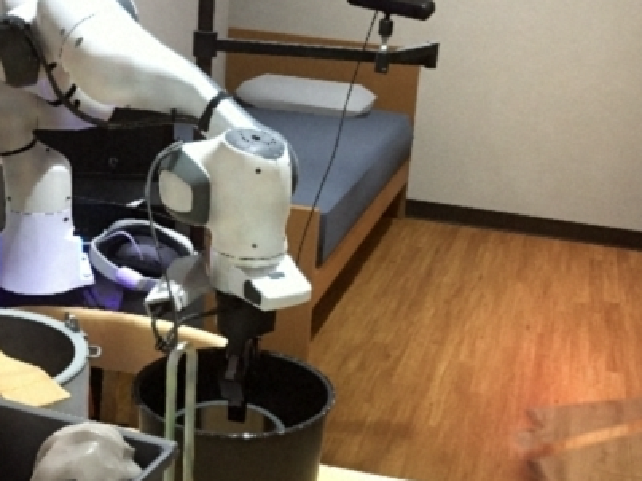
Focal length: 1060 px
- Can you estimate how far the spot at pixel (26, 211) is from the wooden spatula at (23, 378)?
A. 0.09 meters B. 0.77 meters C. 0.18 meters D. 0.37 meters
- B
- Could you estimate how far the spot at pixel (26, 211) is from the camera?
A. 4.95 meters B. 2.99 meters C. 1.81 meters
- C
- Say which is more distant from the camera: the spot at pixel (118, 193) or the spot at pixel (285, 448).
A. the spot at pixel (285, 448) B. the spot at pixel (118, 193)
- B
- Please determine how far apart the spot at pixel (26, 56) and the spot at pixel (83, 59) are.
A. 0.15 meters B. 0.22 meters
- A
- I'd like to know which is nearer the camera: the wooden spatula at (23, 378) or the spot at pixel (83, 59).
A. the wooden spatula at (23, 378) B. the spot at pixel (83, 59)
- A
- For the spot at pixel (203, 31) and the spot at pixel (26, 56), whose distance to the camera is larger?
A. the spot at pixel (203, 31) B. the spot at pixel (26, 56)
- A
